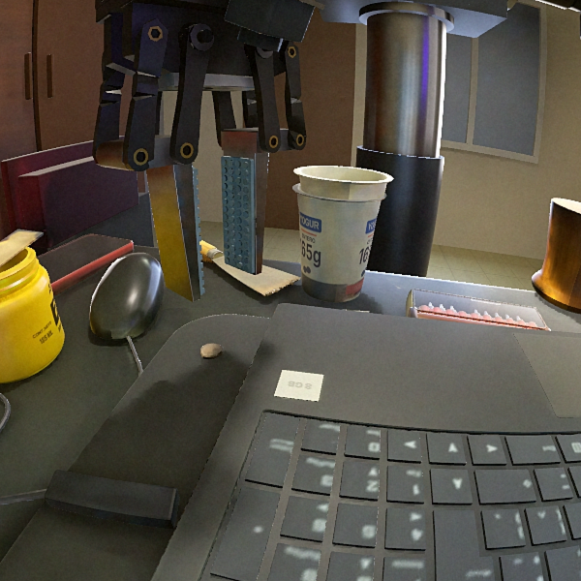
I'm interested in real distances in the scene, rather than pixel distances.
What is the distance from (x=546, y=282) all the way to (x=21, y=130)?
4.316ft

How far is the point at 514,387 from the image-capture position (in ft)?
0.540

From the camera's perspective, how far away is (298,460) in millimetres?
129

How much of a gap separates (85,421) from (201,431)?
75mm

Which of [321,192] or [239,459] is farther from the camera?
[321,192]

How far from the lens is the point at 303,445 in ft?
0.446

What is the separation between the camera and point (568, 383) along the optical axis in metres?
0.163

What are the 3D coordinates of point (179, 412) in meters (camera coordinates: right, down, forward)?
(-0.052, 0.059, 0.168)

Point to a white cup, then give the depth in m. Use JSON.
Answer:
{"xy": [345, 184], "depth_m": 0.257}

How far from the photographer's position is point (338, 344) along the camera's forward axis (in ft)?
0.653

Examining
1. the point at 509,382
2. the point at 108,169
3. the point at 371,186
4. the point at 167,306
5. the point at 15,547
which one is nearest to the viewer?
the point at 15,547

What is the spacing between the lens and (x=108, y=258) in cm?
35.9

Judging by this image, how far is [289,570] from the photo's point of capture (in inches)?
3.53

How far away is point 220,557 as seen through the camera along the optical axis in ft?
0.302

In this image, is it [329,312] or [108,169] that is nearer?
[329,312]

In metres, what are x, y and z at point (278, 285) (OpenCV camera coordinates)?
(-0.010, -0.005, 0.323)

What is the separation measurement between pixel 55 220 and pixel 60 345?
87.2cm

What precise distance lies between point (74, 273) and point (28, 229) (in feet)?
2.618
